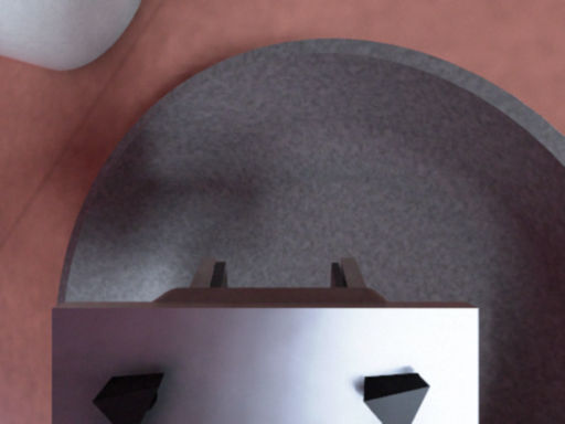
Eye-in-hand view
Question: So how far away from us is the point at 402,31 in this picture? Measure in cm. Roughly is fine.
Answer: ~26 cm

Question: So how far away from us is the point at 465,281 in this picture? Measure in cm. Roughly is fine.
Answer: ~24 cm

Question: So how far away from us is the point at 547,252 in this picture? Measure in cm. Roughly is fine.
Answer: ~20 cm

Question: So how far away from us is the point at 441,369 in this picture? Measure in cm. Roughly is fine.
Answer: ~3 cm

